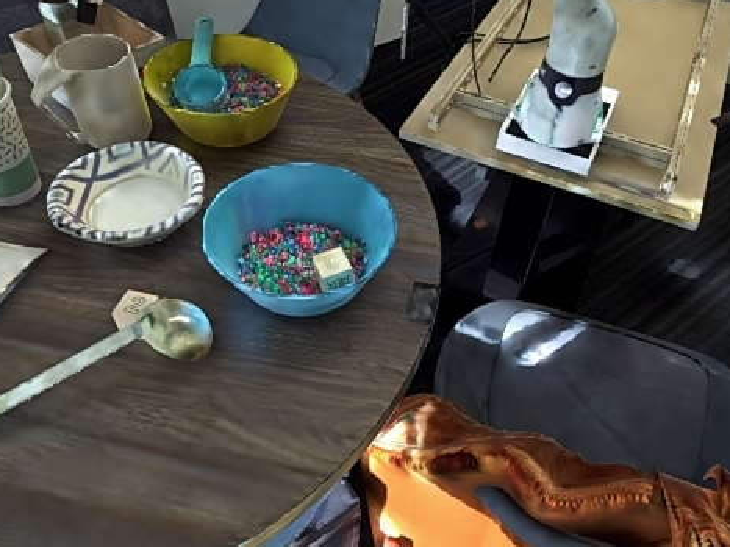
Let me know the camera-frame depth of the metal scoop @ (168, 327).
roughly 48.3 centimetres
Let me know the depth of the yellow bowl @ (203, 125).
roughly 67.3 centimetres
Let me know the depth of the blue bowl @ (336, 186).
roughly 60.5 centimetres
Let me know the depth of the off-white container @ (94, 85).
roughly 64.6 centimetres
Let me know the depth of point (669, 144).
roughly 124.0 centimetres
